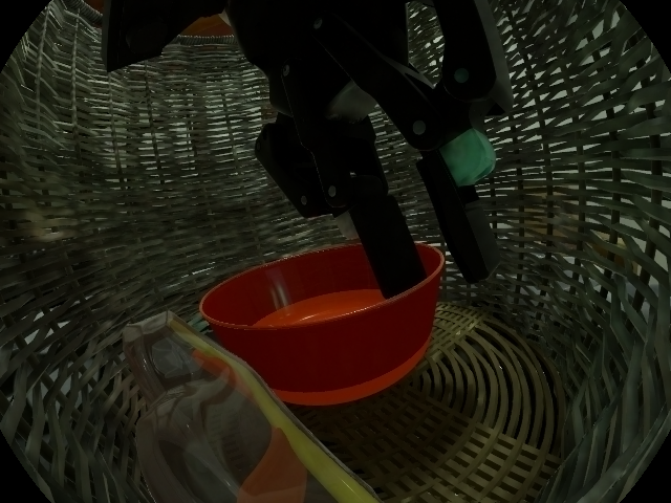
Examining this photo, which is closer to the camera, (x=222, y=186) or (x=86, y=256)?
(x=86, y=256)

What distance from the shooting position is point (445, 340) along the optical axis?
12.1 cm

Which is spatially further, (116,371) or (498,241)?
(498,241)

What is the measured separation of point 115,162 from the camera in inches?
4.25

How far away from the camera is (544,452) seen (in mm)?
42

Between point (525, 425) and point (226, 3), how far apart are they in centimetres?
21.9

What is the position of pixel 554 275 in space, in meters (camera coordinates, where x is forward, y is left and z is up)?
(0.086, -0.096, -0.010)

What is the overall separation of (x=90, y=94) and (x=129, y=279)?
4.76 inches

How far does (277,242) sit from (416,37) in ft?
0.626

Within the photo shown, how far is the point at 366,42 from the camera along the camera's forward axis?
0.202ft

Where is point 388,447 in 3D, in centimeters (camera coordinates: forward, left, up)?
(6.6, -1.7, -6.3)

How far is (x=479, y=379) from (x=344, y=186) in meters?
0.094

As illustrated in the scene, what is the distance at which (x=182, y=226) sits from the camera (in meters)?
0.149

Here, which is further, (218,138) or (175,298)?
(218,138)

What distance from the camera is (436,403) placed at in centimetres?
8.0

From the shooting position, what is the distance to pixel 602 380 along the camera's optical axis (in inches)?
1.45

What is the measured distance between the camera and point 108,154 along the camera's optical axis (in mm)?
103
